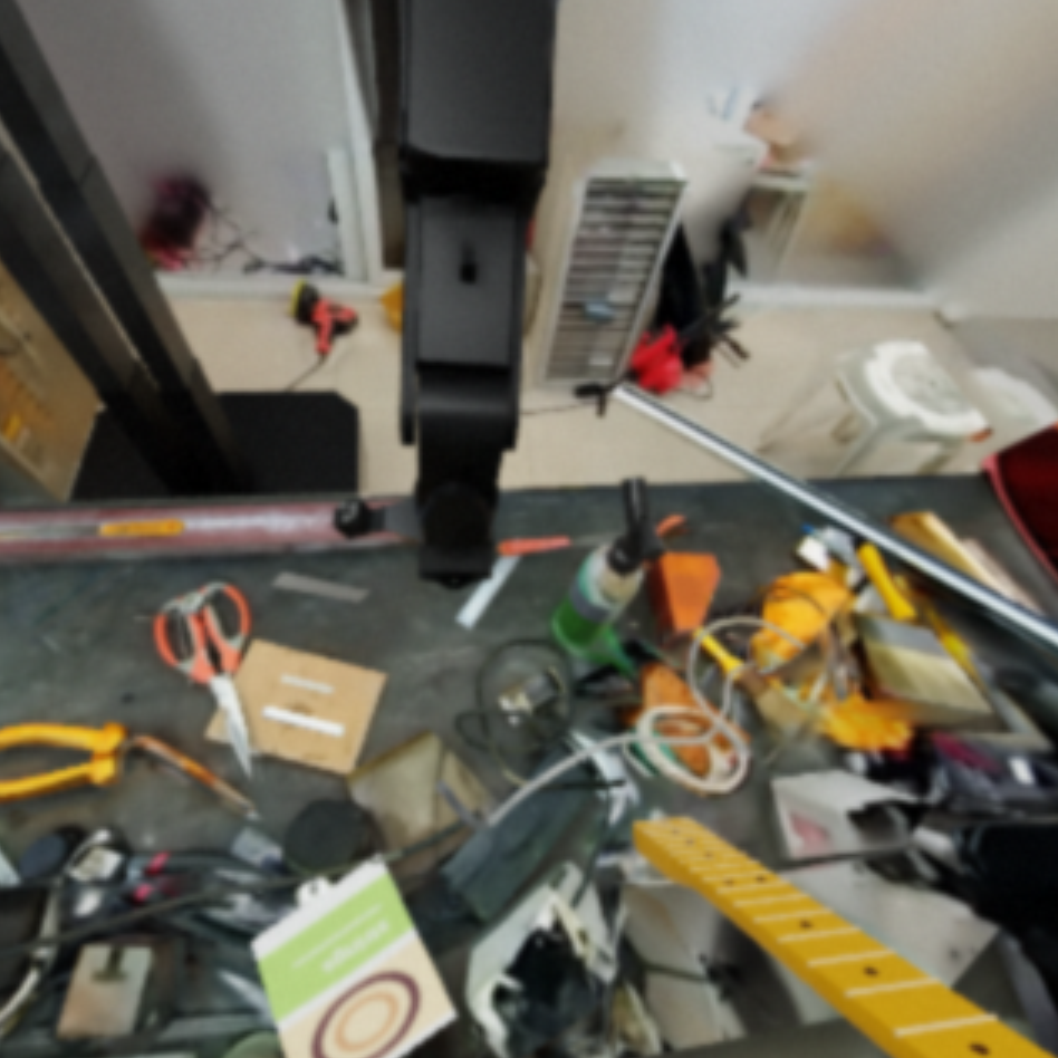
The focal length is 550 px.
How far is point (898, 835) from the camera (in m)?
0.519
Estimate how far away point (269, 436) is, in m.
1.313
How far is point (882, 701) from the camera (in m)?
0.565
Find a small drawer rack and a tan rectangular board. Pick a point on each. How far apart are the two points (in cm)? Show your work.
Small drawer rack: pixel (607, 262), depth ≈ 146.4 cm
Tan rectangular board: pixel (282, 661), depth ≈ 56.9 cm
Difference across the image ≈ 98.5 cm
Depth difference = 146.4 − 56.9 = 89.5 cm
Straight-line distance = √(difference across the image² + depth difference²) = √(98.5² + 89.5²) = 133.1 cm
